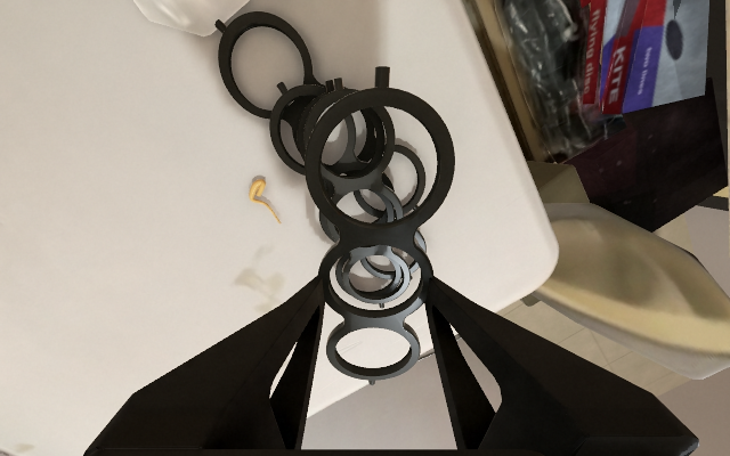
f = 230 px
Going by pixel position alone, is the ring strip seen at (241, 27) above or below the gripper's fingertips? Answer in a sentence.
The ring strip seen at (241, 27) appears above the gripper's fingertips in the photo.
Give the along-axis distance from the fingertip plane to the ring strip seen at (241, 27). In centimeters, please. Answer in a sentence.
The fingertips would draw even with the ring strip seen at (241, 27) after a forward move of 8.0 centimetres.
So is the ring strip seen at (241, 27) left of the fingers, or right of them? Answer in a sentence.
From the hand's current position, the ring strip seen at (241, 27) is to the left.
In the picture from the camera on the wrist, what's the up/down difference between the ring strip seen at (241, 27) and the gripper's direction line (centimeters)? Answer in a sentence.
Relative to where the jaws point in the wrist view, the ring strip seen at (241, 27) is 12.1 centimetres up.
